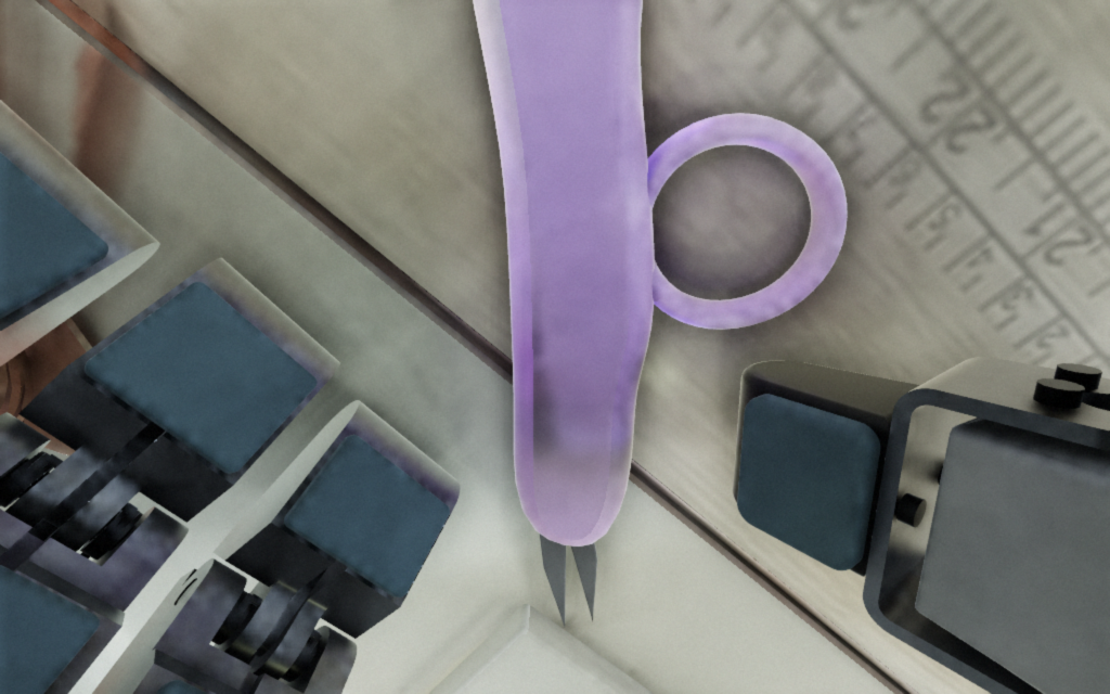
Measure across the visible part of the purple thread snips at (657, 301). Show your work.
True size ≈ 4.7 cm
Opposite edges: (510, 314), (817, 287)
Size in pixels = √((817 − 510)² + (314 − 287)²) = 308 px
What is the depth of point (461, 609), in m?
0.120
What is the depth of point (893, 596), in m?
0.073
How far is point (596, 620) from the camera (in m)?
0.121
